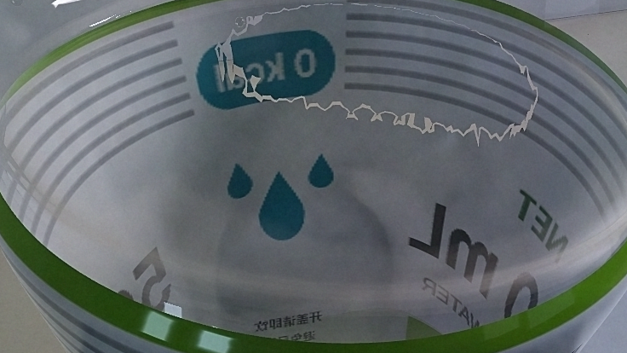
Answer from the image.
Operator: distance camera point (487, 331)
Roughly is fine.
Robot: 4cm.
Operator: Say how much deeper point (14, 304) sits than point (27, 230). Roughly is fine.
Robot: 20cm.
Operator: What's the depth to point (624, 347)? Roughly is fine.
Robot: 23cm.
